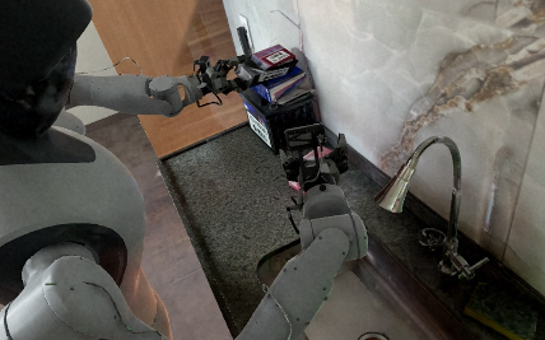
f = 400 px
Check which of the chrome tap at x=399, y=182 and the black carton at x=250, y=75 is farther from the camera.
Answer:
the black carton
What's the z-distance of the surface at x=12, y=8 from the camera? Measure in centimeters.
Answer:
46.2cm
Where along the depth axis is the surface at x=363, y=164, counting from the camera? Measure in centimeters.
Answer:
116.4cm
